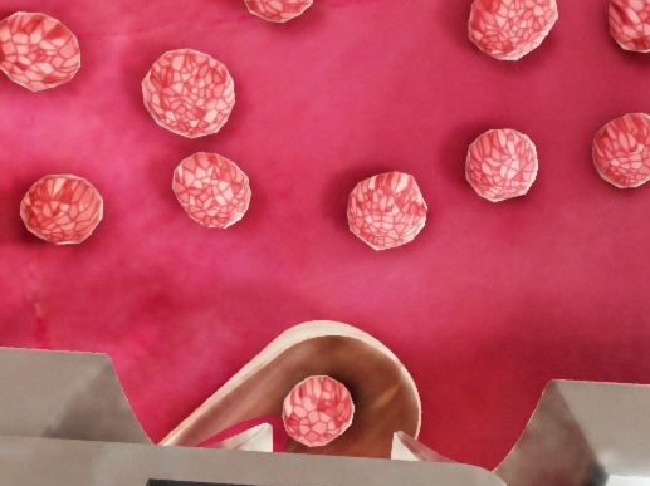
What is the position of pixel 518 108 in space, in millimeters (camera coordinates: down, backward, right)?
(-54, -186, 77)

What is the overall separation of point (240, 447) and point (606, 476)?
8.9 centimetres

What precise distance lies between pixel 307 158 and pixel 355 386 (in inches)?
4.11

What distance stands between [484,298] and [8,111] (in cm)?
20.4

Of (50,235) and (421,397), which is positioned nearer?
(50,235)

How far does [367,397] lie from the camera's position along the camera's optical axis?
8.58 inches

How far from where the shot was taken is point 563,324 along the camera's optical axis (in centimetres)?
22.0

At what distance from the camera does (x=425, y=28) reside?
0.17 metres

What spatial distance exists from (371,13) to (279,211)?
8.3cm

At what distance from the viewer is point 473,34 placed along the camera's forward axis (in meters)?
0.17

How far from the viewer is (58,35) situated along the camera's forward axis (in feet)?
0.53

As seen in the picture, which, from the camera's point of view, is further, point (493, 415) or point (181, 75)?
point (493, 415)

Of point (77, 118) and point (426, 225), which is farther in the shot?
point (426, 225)

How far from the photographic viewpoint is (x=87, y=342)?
20.1cm

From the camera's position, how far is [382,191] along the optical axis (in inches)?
7.09

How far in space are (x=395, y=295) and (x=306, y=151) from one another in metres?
0.08

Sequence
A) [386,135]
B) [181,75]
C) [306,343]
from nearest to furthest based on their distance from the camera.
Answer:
1. [181,75]
2. [386,135]
3. [306,343]

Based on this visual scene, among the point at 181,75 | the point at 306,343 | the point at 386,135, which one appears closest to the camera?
the point at 181,75

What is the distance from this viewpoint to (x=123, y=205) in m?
0.19

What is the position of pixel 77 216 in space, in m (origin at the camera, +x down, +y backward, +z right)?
(-0.010, -0.171, -0.086)

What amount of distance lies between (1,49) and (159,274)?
0.310 ft

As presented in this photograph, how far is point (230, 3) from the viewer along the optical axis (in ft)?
0.56

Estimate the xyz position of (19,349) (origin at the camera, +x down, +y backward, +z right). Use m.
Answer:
(0.011, -0.053, -0.032)
